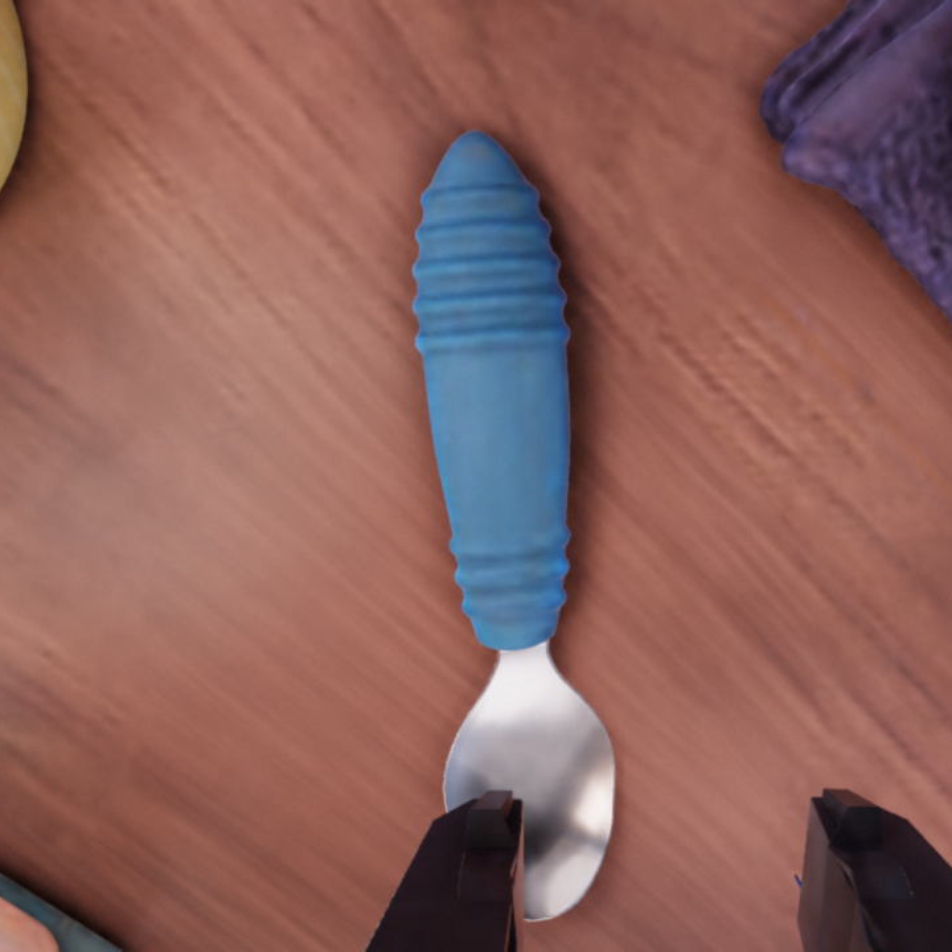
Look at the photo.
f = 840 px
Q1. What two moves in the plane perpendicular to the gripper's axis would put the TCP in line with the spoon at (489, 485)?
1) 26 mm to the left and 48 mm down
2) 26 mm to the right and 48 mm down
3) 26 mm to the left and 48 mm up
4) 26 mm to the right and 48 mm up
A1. 3) 26 mm to the left and 48 mm up

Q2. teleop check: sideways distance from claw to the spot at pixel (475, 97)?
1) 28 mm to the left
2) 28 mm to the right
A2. 1) 28 mm to the left

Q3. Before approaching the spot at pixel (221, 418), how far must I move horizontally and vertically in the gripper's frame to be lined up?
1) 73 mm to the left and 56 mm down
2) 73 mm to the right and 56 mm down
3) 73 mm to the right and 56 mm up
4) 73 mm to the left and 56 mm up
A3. 4) 73 mm to the left and 56 mm up

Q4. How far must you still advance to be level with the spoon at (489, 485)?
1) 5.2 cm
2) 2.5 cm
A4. 2) 2.5 cm

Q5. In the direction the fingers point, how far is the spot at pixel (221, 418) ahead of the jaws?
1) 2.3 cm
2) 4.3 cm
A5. 2) 4.3 cm

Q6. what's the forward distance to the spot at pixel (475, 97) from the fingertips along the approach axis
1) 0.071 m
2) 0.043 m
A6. 2) 0.043 m

